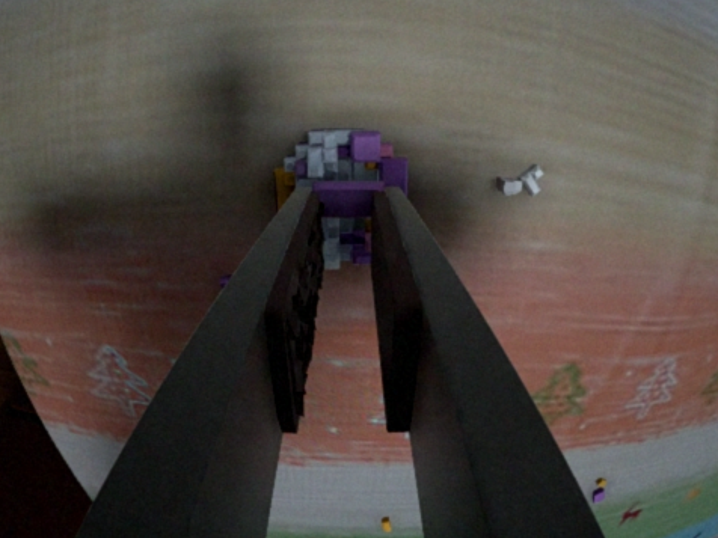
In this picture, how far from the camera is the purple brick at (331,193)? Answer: 89 mm
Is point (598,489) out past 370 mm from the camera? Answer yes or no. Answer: no
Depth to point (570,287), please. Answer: 147 mm
